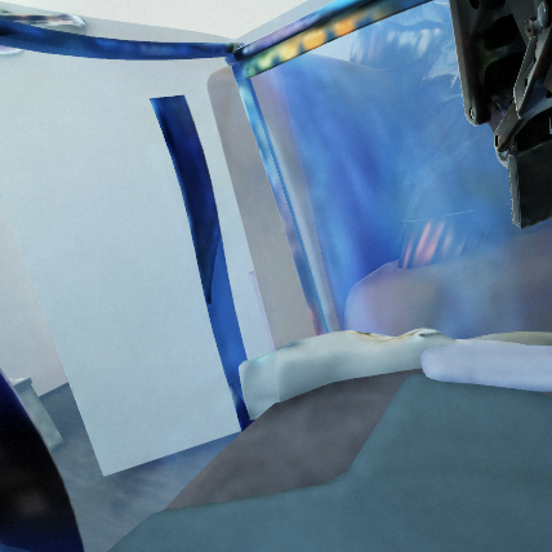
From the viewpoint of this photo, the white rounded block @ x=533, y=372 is 15.3 centimetres away.
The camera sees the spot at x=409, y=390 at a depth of 16.1 centimetres.
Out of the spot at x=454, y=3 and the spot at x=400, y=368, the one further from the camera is the spot at x=400, y=368.
